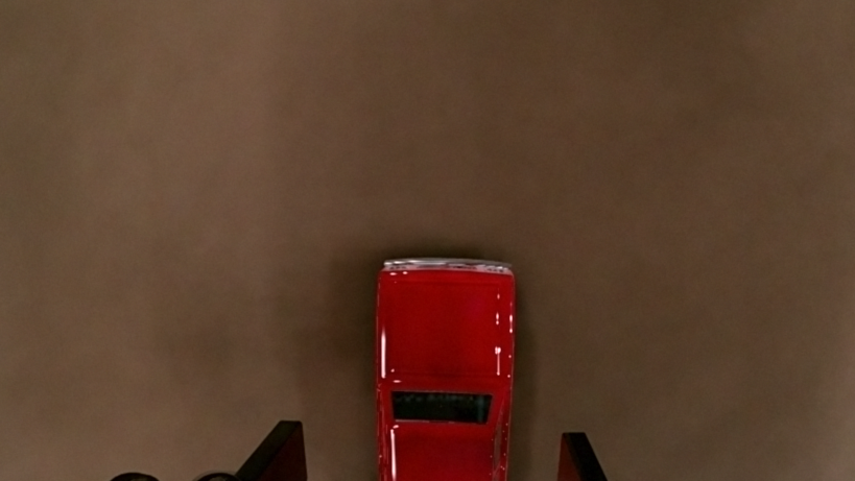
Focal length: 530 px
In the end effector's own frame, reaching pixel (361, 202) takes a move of 2.7 cm to the left, 7.4 cm up and 3.4 cm forward.
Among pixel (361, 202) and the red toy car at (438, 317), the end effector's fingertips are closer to the red toy car.
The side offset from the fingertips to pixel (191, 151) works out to 9.4 cm to the left.
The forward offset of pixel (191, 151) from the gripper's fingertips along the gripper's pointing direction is 3.4 cm.
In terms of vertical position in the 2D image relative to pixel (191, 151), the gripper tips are further down.
